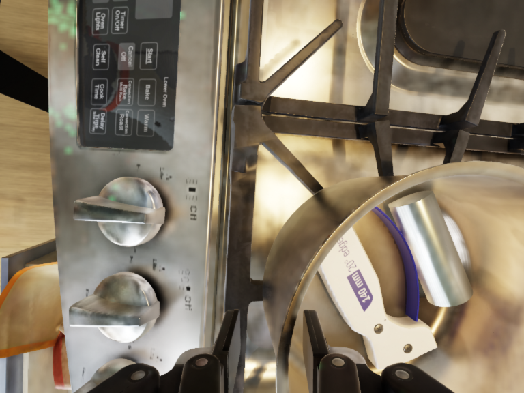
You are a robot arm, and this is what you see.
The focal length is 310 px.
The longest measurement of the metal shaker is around 82 millimeters.
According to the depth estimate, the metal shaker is 211 millimeters from the camera.
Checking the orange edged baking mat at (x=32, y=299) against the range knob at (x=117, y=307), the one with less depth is the range knob.
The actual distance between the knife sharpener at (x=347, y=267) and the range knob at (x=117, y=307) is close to 162 millimeters.
